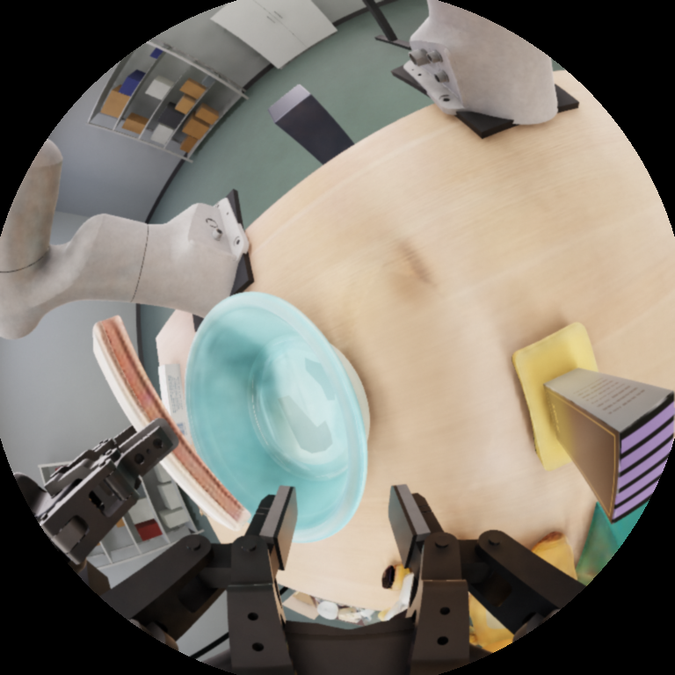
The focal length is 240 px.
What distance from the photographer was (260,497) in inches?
8.61

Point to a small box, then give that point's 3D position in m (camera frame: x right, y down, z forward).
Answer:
(597, 424), at (0.103, 0.035, 0.051)

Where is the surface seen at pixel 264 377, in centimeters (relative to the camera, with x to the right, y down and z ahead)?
(-9.1, 5.0, 29.3)

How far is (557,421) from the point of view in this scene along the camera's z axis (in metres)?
0.106

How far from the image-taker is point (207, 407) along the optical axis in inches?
10.26

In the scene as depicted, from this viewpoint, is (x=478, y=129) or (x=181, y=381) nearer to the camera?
(x=478, y=129)

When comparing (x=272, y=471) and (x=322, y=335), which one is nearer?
(x=322, y=335)

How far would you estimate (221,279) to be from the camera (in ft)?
1.001

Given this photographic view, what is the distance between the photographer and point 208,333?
0.228 metres

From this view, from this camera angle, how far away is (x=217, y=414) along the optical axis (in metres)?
0.268

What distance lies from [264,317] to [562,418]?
23.9 centimetres

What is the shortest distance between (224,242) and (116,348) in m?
0.257

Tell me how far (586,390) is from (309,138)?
50.2 centimetres

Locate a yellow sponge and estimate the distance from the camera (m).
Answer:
[540, 366], 0.127 m

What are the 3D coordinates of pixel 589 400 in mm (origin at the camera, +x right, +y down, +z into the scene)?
(117, 29, 66)

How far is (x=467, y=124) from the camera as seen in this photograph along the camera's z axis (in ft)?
0.531

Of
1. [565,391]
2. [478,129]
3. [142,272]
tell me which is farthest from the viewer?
[142,272]

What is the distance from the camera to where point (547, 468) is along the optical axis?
0.377 ft
